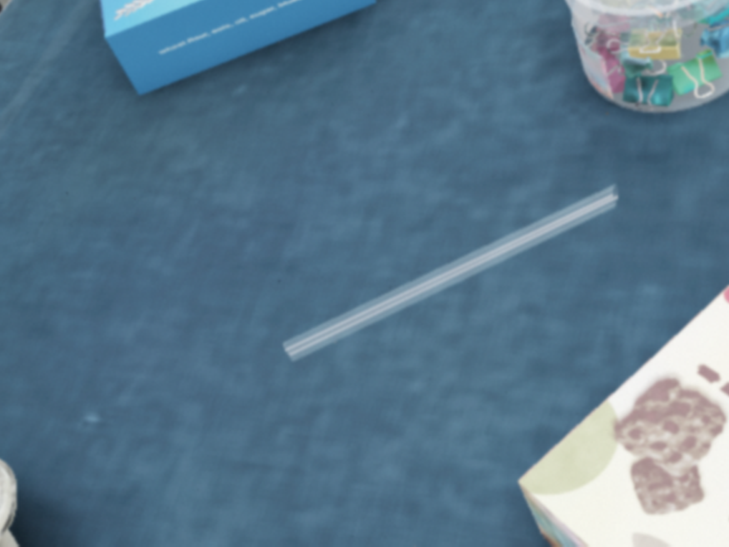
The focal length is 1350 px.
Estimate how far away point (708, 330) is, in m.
0.56
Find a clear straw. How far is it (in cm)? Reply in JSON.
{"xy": [471, 262], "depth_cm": 67.2}
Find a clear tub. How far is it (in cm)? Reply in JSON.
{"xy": [691, 65], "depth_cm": 68.6}
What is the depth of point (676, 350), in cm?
56.2
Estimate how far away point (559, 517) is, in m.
0.53
